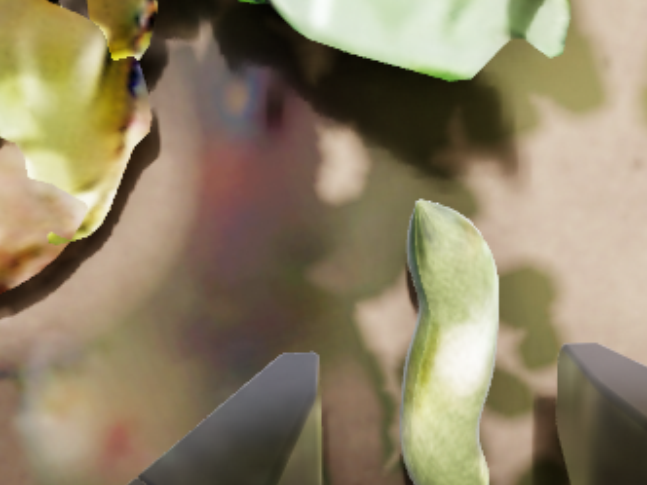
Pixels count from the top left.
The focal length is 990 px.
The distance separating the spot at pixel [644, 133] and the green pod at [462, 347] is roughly 1.3 inches.
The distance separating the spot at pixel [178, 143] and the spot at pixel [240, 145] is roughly 0.3 inches.
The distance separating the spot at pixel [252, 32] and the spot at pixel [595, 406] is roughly 2.1 inches.
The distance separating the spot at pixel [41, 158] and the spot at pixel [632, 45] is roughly 2.6 inches.
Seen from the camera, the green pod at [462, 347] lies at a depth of 4.4 inches.
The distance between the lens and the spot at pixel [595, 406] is 3.7 inches.
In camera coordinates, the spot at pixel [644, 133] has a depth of 4.4 inches.
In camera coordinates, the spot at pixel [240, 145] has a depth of 4.5 inches.
